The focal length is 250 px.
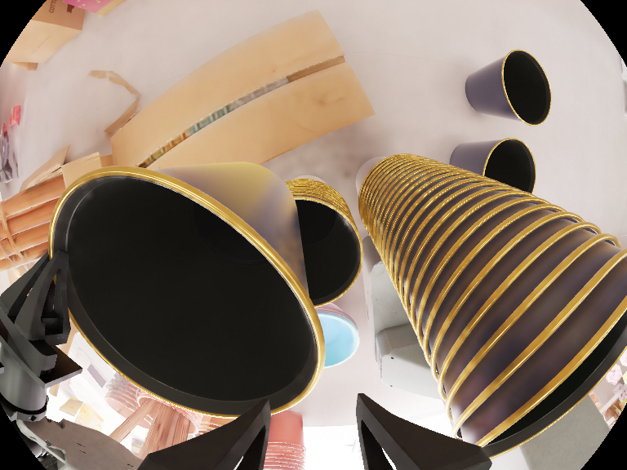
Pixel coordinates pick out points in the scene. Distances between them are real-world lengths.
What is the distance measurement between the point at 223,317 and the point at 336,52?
2.118 feet

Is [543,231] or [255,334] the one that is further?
[255,334]

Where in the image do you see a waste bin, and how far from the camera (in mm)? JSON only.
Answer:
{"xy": [217, 246], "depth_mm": 410}

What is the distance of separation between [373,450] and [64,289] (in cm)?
25.5

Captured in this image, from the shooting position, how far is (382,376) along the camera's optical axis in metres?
0.745

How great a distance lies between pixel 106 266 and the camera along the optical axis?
0.196 metres

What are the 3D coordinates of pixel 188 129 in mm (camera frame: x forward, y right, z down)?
(606, -363, -308)

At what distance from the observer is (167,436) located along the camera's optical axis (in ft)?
2.084

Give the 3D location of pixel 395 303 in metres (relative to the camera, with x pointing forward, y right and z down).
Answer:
(0.735, 0.263, 0.218)

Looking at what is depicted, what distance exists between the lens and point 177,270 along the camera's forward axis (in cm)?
31.9

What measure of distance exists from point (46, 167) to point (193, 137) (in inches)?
25.70

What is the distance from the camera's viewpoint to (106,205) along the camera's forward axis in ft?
0.524

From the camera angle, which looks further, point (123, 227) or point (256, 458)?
point (123, 227)

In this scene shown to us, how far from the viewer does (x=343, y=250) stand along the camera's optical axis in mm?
581

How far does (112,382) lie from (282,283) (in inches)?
63.56

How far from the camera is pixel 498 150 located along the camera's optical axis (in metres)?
0.663

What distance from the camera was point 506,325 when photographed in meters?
0.114

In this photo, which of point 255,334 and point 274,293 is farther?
point 274,293
